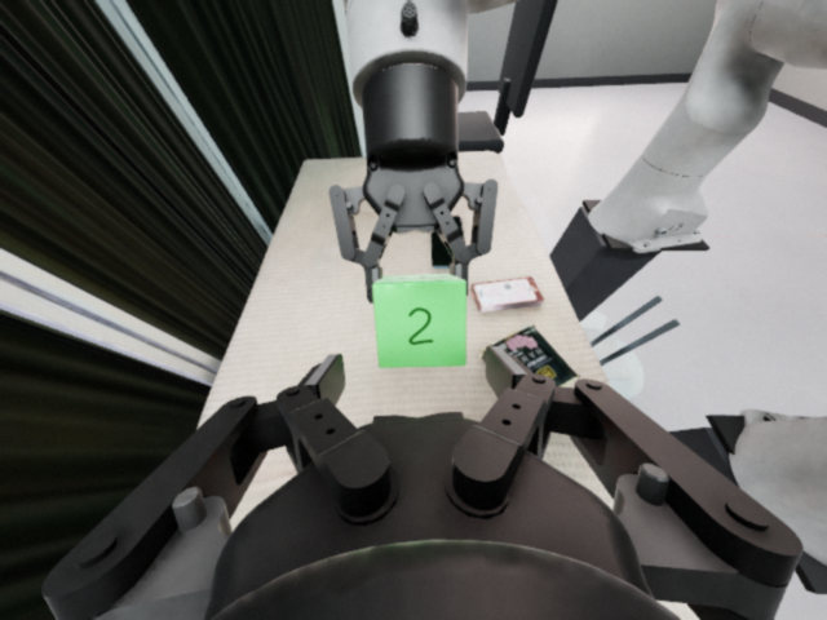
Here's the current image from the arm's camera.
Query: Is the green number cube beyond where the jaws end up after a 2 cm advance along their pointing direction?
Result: Yep.
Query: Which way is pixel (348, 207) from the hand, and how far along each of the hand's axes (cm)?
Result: Left 5 cm / up 10 cm / forward 7 cm.
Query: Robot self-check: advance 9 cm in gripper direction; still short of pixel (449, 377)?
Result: Yep.
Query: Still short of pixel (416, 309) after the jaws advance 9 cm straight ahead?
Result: Nope.
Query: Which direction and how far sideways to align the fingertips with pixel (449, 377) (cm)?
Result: Right 6 cm.
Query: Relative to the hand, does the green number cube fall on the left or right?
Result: Right.
